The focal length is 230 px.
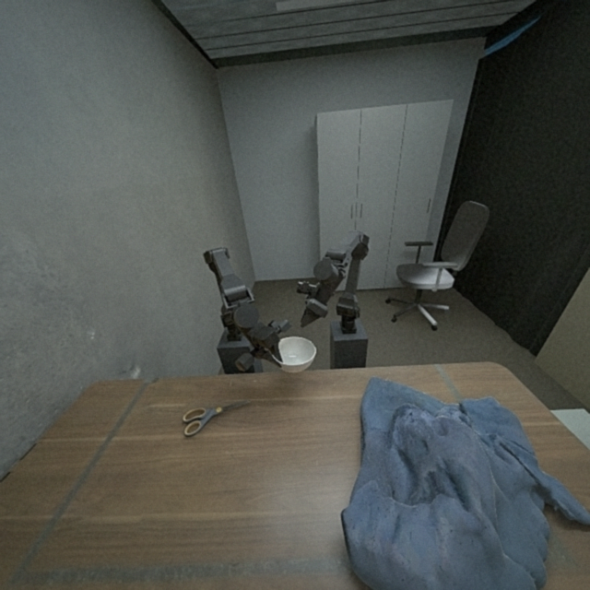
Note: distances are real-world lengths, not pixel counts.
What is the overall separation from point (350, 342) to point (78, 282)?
1.057 m

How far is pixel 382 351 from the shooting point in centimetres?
207.8

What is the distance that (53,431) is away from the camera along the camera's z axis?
712mm

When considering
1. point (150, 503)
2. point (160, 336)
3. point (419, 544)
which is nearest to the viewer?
point (419, 544)

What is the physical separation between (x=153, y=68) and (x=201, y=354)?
1.801m

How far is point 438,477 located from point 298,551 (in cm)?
30.6

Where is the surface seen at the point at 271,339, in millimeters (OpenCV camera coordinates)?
(-61, 116, 601)

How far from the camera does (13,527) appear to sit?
1.701 ft

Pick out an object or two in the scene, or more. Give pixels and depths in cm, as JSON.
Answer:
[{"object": "white bowl", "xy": [300, 351], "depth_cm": 77.7}, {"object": "blue cloth", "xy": [406, 527], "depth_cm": 38.3}]

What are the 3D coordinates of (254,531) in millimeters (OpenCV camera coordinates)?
(-83, 490, 482)

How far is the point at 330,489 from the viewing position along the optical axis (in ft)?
1.751

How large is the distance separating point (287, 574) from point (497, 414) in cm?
60.8

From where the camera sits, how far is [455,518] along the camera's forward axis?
36.7 cm

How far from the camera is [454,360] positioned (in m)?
1.924

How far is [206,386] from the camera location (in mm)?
815

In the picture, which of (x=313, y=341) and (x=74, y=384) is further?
(x=313, y=341)

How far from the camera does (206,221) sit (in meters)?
1.958

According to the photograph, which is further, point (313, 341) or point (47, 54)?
point (313, 341)
